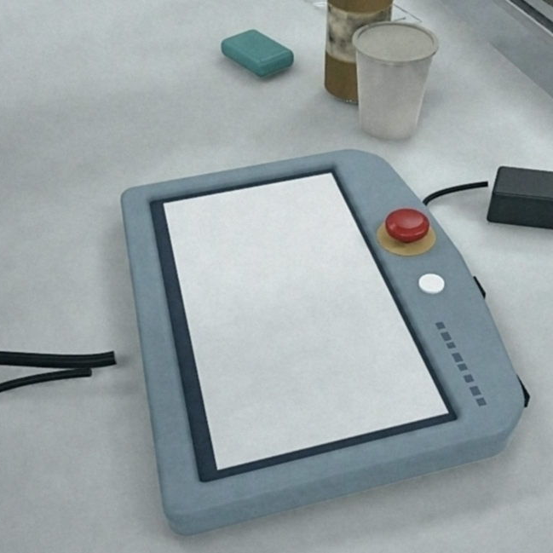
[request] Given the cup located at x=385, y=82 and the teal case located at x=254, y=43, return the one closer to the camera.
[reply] cup
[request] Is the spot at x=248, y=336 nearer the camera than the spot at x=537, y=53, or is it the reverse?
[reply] spot at x=248, y=336
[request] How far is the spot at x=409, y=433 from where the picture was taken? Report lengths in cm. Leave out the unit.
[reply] 43.5
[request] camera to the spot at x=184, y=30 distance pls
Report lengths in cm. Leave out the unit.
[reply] 87.6
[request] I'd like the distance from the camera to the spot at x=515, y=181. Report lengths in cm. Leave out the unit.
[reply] 60.4
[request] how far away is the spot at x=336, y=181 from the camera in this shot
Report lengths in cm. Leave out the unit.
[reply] 61.6
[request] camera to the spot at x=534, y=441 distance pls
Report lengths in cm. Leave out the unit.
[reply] 46.5
